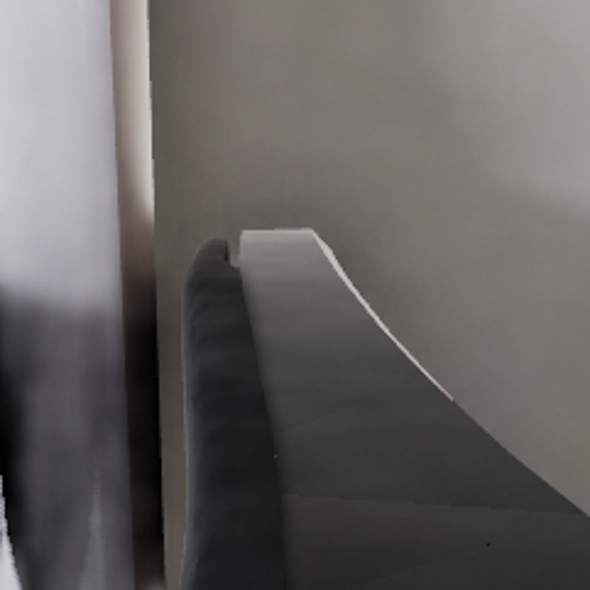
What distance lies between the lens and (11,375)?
0.07 m

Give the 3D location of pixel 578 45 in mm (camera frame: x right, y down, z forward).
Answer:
(18, -16, 78)

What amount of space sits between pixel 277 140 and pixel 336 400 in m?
0.04

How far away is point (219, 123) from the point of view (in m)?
0.09

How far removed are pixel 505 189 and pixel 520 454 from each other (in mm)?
20

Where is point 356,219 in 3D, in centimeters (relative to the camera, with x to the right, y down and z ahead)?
(0.4, -0.5, 8.8)

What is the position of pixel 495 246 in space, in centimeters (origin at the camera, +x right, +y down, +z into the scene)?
(1.4, -0.3, 8.6)

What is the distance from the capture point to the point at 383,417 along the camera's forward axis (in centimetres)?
4.4

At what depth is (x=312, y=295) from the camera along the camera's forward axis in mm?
58

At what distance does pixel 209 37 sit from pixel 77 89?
3.1 cm

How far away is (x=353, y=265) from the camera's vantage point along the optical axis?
0.09 m

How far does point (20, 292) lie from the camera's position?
0.203ft

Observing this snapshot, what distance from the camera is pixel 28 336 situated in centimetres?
6.3

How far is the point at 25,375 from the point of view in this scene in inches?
2.52

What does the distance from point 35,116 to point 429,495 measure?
2.8cm

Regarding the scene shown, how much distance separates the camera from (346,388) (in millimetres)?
47
